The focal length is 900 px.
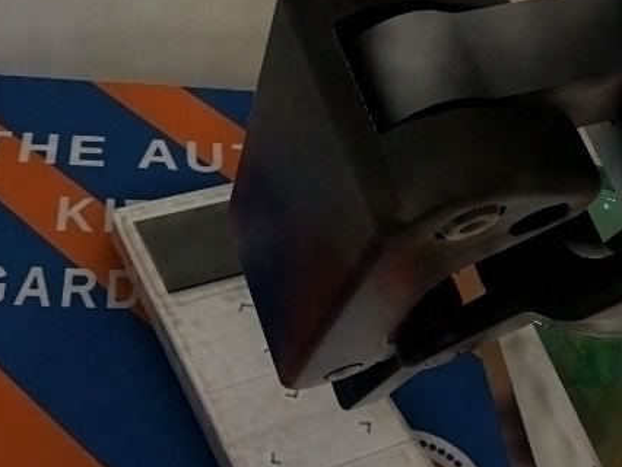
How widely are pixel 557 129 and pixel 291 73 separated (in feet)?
0.080

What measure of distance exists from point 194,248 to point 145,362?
34 mm

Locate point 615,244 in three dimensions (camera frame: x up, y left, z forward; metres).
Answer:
(-0.002, -0.065, 0.201)

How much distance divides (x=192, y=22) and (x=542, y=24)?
273mm

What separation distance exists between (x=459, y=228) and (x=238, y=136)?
22.0 cm

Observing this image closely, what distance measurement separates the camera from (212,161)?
0.281 meters

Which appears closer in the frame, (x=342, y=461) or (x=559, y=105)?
(x=559, y=105)

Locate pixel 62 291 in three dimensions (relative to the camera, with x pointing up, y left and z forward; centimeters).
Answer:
(-1.5, 6.6, 23.6)

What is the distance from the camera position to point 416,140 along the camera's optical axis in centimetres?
7.3

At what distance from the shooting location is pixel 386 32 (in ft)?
0.255

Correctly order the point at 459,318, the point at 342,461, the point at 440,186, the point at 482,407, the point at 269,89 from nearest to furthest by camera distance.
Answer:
the point at 440,186 < the point at 269,89 < the point at 459,318 < the point at 342,461 < the point at 482,407

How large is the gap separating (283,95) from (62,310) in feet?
0.524

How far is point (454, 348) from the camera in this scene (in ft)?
0.418

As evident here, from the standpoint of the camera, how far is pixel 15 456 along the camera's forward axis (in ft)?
0.660

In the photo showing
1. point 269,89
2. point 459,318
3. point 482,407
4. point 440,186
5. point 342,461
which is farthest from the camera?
point 482,407

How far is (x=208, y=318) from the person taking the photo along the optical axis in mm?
223

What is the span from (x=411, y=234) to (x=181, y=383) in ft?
0.508

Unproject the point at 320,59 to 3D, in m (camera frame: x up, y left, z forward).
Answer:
(0.015, -0.001, 0.079)

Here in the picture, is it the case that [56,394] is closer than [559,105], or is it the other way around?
[559,105]

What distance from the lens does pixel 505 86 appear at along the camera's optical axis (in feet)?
0.258

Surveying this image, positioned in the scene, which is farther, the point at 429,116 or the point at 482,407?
the point at 482,407

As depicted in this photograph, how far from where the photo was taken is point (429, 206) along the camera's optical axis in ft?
0.236

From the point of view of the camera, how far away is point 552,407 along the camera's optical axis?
0.283m
